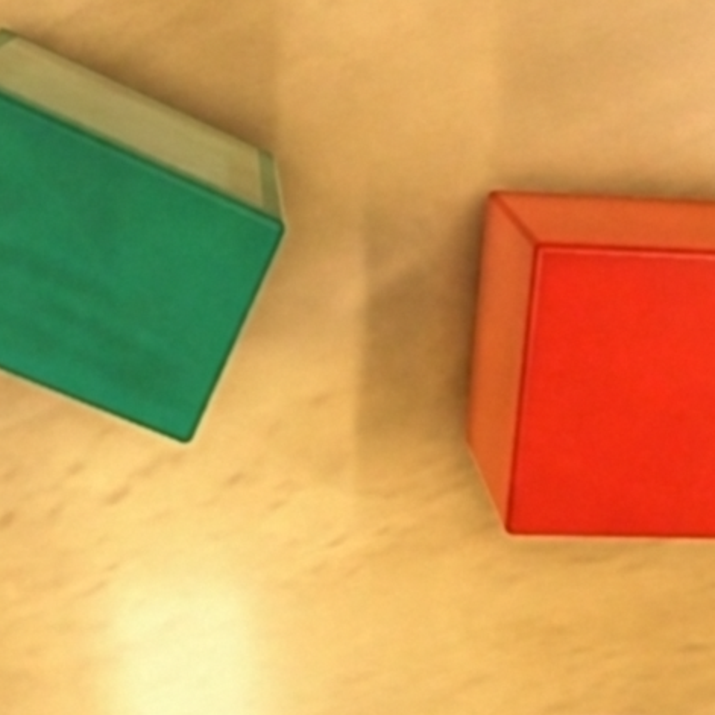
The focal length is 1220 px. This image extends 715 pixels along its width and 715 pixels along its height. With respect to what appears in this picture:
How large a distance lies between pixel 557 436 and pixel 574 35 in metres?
0.05

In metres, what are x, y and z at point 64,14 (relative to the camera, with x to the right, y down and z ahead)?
(-0.037, -0.043, 0.151)

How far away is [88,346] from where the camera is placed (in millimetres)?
126

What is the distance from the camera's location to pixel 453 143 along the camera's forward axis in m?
0.16

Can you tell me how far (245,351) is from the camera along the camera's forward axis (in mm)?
169

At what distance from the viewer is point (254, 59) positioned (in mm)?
155

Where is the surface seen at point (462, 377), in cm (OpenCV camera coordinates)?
(1.5, 0.3, 17.3)

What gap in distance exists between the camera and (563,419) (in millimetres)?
145

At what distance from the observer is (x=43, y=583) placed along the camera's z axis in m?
0.18

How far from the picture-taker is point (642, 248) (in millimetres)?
139

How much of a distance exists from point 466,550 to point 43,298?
84 millimetres

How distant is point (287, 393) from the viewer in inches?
6.76

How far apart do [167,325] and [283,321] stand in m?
0.04
